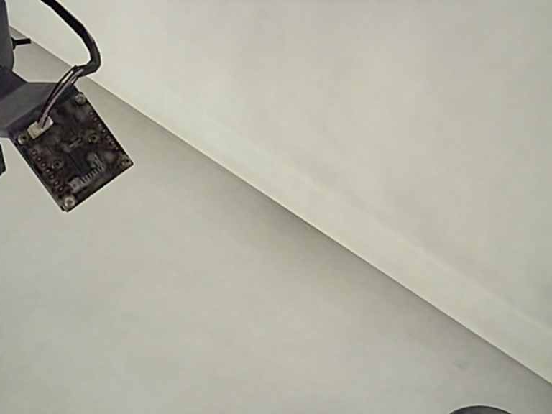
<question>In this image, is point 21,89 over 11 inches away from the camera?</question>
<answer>Yes.</answer>
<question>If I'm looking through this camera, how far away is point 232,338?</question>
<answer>About 34.7 inches.</answer>
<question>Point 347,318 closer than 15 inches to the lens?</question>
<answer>No.</answer>
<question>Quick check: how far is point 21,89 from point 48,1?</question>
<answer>About 1.5 inches.</answer>
